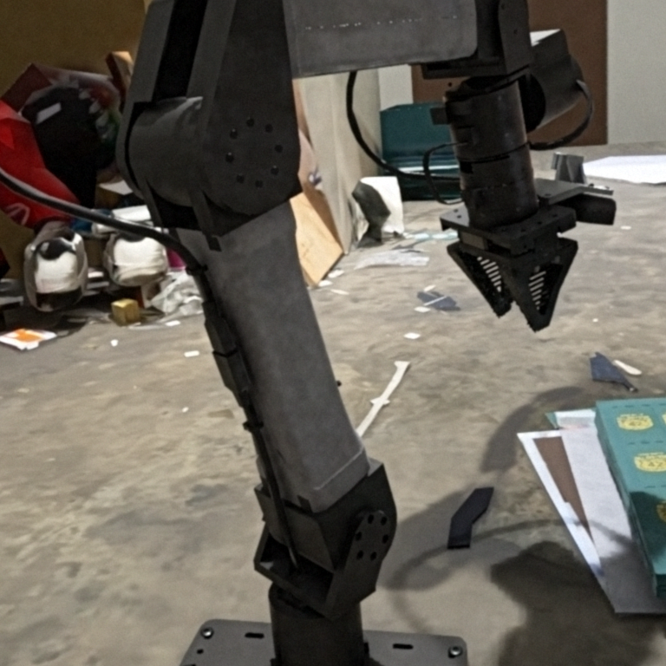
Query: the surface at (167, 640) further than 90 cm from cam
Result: nope
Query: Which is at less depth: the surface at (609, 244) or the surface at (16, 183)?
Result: the surface at (16, 183)
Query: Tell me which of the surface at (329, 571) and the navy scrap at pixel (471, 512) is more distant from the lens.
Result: the navy scrap at pixel (471, 512)
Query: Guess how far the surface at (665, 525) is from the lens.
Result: 62.5 cm
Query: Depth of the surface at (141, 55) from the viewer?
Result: 43.3 cm
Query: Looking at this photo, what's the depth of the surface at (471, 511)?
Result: 74.4 cm
